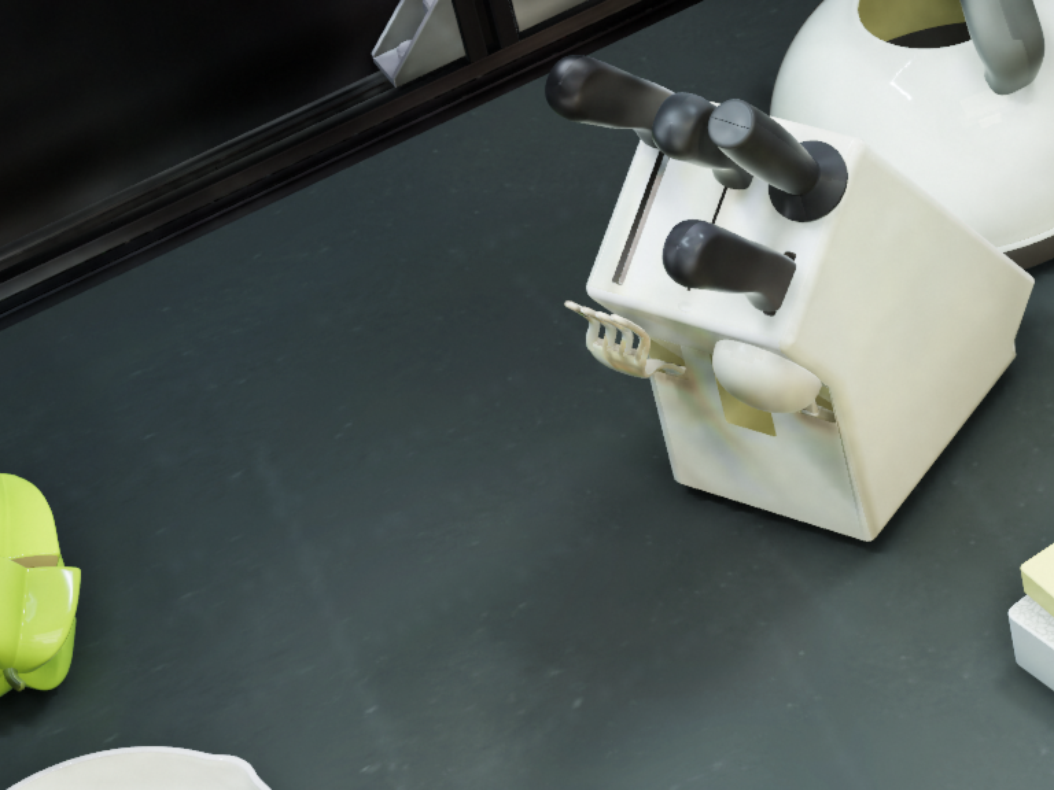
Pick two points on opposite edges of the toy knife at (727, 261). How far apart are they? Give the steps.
True size ≈ 1.7 cm
Edge pixels: (715, 292), (738, 236)
Apparent size = √((738 − 715)² + (292 − 236)²) = 61 px
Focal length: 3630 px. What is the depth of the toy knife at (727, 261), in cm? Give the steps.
Depth = focal length × true size ÷ apparent size = 3630 × 1.7 ÷ 61 = 101.2 cm
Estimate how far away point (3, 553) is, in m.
1.12
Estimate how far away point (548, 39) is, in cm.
130.1
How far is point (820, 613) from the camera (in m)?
1.08
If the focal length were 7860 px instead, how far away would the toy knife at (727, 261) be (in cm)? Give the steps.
Depth = focal length × true size ÷ apparent size = 7860 × 1.7 ÷ 61 = 219.0 cm
